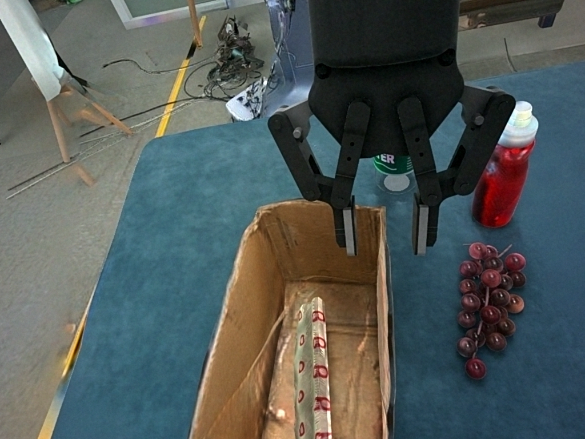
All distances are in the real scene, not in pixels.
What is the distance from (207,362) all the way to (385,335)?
0.477 ft

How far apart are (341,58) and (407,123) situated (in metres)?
0.05

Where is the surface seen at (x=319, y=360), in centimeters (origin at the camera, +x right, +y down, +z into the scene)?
(2.5, 12.8, 34.7)

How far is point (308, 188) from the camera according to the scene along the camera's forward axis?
24.1 cm

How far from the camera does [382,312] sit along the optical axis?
13.18 inches

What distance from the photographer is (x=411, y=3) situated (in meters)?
0.16

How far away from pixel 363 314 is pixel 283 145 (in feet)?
0.97

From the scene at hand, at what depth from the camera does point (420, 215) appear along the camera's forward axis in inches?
9.35

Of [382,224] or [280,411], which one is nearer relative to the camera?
[382,224]

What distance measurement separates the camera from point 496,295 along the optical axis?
42.1cm

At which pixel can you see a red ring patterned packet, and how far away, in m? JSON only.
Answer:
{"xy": [312, 352], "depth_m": 0.362}

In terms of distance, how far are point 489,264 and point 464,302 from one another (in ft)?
0.18

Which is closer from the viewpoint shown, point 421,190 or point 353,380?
point 421,190

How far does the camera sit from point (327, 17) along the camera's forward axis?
17.9cm

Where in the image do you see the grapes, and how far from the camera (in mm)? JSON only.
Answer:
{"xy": [492, 315], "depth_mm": 398}

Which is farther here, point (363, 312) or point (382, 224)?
point (363, 312)

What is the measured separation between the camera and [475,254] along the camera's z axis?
0.45 meters

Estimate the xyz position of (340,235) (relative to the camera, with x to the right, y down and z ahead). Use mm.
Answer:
(32, 11, 259)

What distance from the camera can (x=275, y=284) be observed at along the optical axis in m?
0.44
